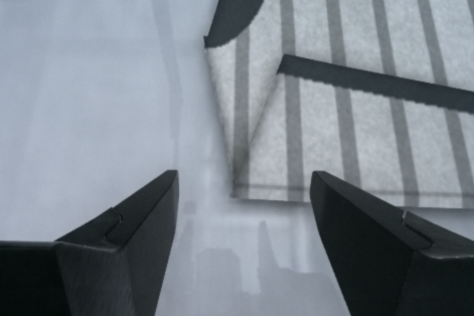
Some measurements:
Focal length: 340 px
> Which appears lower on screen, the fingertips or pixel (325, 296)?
In the image, pixel (325, 296) appears lower than the fingertips.
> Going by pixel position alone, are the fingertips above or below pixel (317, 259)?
The fingertips appear above pixel (317, 259) in the picture.
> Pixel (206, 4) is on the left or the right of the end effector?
Left, no doubt.
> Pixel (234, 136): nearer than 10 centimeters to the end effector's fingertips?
yep
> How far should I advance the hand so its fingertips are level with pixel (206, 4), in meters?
Approx. 0.128 meters.
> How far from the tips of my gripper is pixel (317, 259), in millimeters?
Approximately 70 millimeters.
